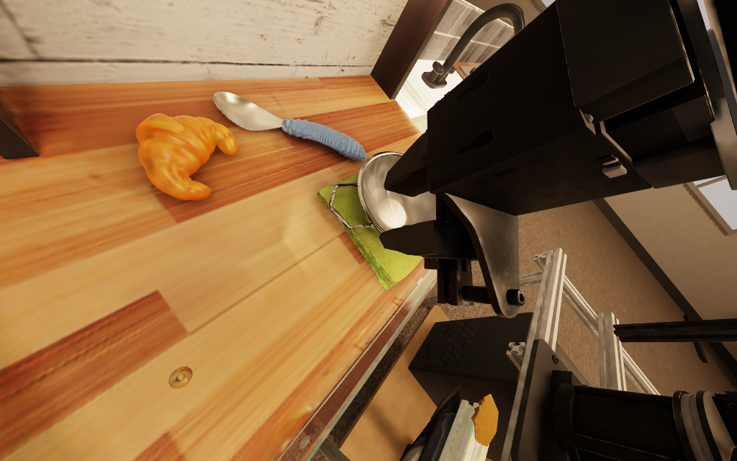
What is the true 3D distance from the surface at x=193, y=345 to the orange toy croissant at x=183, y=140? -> 0.113 meters
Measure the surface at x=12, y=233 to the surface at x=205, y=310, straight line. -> 0.085 meters
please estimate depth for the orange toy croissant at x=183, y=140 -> 0.127 meters
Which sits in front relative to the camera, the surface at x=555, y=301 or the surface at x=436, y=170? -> the surface at x=436, y=170
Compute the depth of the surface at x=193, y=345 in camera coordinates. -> 0.113 meters
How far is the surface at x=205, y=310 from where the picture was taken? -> 0.121 meters
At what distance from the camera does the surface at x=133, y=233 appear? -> 0.119 meters
